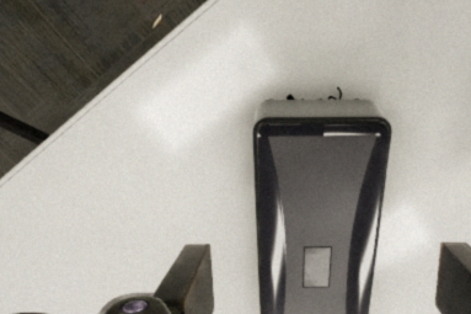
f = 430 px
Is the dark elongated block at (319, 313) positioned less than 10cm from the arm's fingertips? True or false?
True
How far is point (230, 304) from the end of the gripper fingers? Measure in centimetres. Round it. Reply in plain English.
It measures 10cm.
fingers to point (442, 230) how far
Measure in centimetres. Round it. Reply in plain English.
Looks like 9cm.
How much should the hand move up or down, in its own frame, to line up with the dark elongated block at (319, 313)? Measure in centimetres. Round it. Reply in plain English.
It's 4cm down.
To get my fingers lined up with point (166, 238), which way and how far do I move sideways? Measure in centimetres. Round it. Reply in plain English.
From here, 7cm left.
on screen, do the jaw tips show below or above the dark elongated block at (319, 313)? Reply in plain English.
In the picture, the jaw tips are above the dark elongated block at (319, 313).
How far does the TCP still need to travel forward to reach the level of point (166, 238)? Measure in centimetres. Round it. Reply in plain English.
6cm.
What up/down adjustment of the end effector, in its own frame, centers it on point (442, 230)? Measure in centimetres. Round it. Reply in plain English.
It's 1cm down in the gripper's frame.
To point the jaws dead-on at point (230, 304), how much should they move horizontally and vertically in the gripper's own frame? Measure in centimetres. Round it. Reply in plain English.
Go 4cm left and 5cm down.
